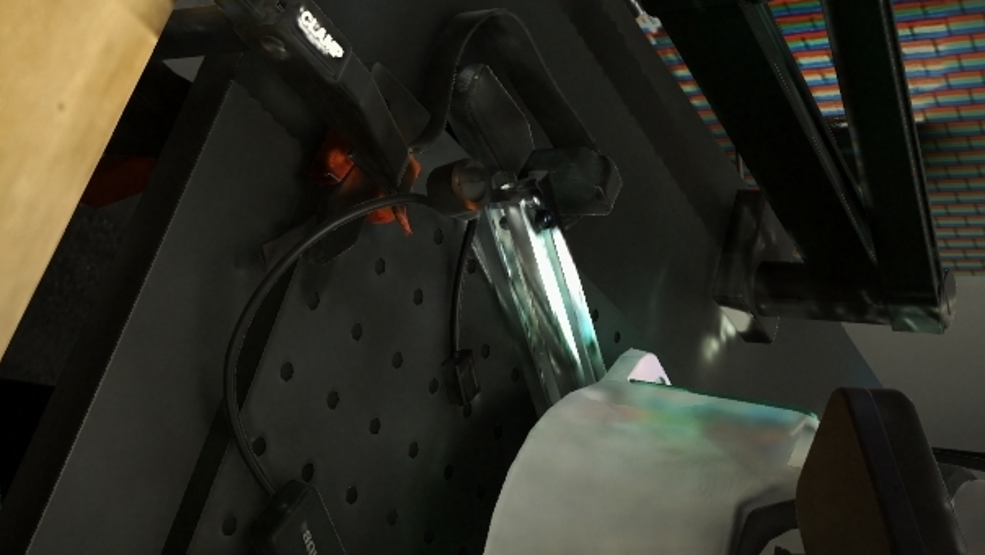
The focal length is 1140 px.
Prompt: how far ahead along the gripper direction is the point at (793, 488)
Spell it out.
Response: twelve centimetres

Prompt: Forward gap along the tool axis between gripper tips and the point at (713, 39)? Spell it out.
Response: thirty-four centimetres

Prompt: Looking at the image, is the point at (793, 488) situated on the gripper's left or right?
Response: right

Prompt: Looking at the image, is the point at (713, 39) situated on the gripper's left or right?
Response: right

